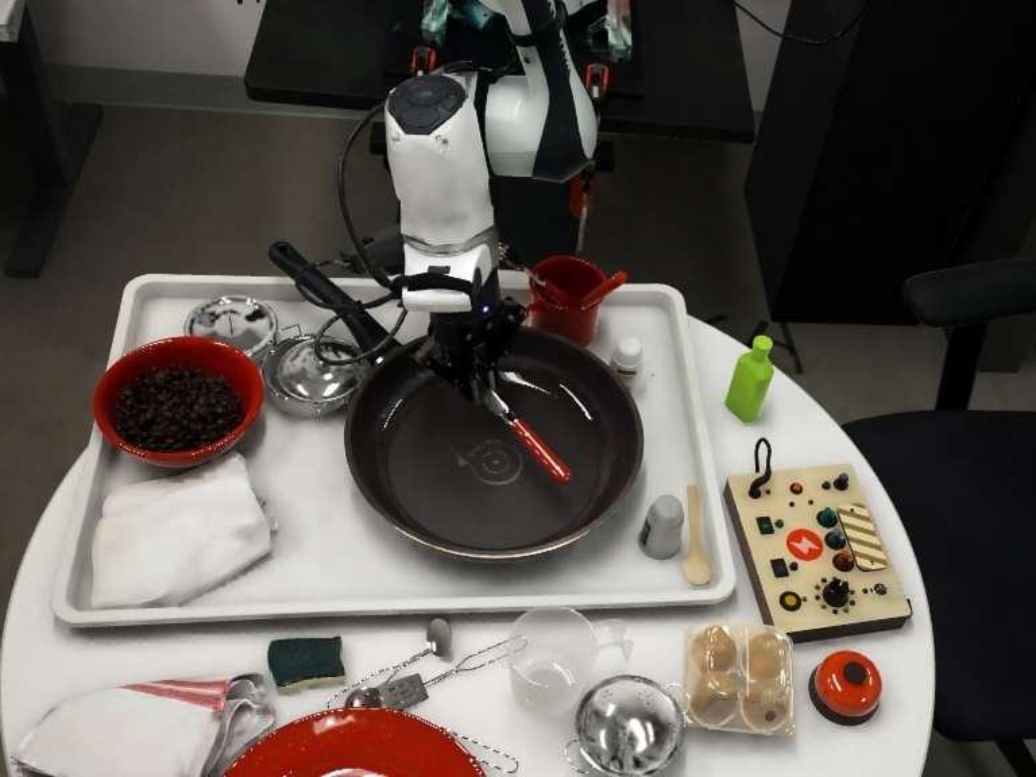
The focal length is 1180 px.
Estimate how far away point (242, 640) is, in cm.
111.5
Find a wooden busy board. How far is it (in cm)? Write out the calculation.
Position in the image: (842, 582)
Edge pixels: (747, 573), (879, 532)
Size in pixels = √((879 - 747)² + (573 - 532)²) = 138 px
Actual size ≈ 15.3 cm
Depth = focal length · actual size / size in pixels = 1180 · 15.3 / 138 = 130.8 cm
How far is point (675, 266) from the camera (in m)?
2.61
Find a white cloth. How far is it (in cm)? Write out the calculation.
Position in the image: (151, 549)
Edge pixels: (91, 564), (266, 508)
Size in pixels = √((266 - 91)² + (564 - 508)²) = 184 px
Actual size ≈ 16.7 cm
Depth = focal length · actual size / size in pixels = 1180 · 16.7 / 184 = 107.1 cm
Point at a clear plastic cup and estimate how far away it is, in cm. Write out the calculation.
Position in the image: (564, 649)
Edge pixels: (511, 689), (595, 621)
Size in pixels = √((595 - 511)² + (689 - 621)²) = 108 px
Actual size ≈ 10.0 cm
Depth = focal length · actual size / size in pixels = 1180 · 10.0 / 108 = 109.3 cm
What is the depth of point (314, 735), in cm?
104.6
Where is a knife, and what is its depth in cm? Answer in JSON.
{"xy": [559, 474], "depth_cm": 121.1}
